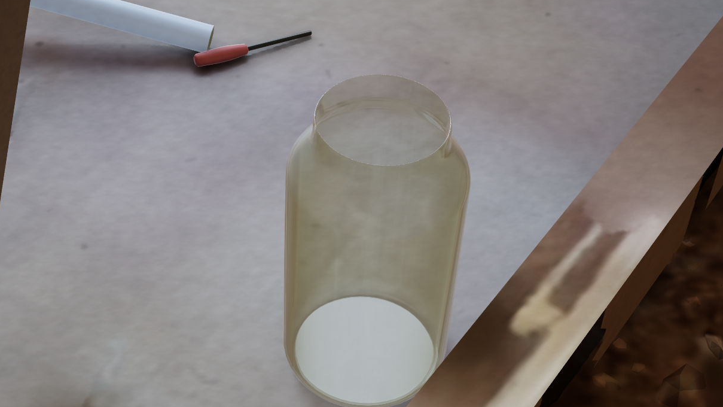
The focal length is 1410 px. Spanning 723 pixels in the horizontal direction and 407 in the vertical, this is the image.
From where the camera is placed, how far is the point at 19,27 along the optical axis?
1.547 feet

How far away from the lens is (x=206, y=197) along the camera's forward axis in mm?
1178

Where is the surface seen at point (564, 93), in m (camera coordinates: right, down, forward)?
(0.187, -0.102, 1.297)

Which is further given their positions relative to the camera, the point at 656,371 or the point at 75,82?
the point at 75,82

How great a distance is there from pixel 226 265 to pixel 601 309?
30.4 cm

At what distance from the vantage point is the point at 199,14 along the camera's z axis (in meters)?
1.351

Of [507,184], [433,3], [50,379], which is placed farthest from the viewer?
[433,3]

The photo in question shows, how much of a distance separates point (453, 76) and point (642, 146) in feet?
0.769

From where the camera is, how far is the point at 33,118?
123.6 centimetres

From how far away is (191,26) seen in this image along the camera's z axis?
1290 mm

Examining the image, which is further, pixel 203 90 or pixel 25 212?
pixel 203 90

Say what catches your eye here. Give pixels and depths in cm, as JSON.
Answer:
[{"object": "white plastic pipe", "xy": [186, 33], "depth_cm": 128.9}, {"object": "clear jar", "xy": [362, 349], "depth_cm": 97.5}]

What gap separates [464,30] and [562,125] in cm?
15.4

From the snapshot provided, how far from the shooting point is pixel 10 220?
1148mm

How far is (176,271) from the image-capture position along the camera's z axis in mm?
1118

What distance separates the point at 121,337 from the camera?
3.503 feet

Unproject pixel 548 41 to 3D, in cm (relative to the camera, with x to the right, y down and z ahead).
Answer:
(17.9, -15.5, 134.9)

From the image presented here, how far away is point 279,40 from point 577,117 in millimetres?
286
